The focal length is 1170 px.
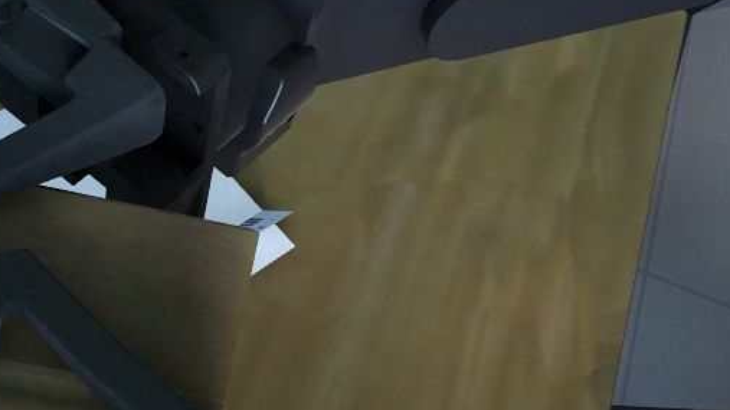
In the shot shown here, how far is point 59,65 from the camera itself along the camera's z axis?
0.302 metres

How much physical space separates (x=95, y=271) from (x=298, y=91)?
11.4 cm

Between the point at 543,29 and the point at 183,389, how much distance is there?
0.231 metres

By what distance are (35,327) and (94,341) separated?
0.088 ft

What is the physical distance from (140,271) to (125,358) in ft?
0.131

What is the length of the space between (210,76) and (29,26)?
0.048 m

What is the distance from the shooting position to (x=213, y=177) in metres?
0.533

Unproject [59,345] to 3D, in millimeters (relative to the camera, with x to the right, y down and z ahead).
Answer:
(-66, 31, 257)

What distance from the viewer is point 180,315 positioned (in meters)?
0.284

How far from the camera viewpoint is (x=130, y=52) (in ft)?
1.120

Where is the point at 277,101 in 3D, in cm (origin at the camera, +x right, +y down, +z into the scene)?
(-2.8, -3.3, 36.9)

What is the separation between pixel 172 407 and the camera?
0.796 feet

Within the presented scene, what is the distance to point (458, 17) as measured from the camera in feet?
1.345

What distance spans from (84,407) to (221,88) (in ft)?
0.323

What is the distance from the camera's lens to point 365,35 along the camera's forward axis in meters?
0.409

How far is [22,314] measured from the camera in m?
0.276

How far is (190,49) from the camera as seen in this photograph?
31.9 centimetres

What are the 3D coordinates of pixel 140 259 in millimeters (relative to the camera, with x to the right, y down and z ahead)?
(-55, 13, 290)
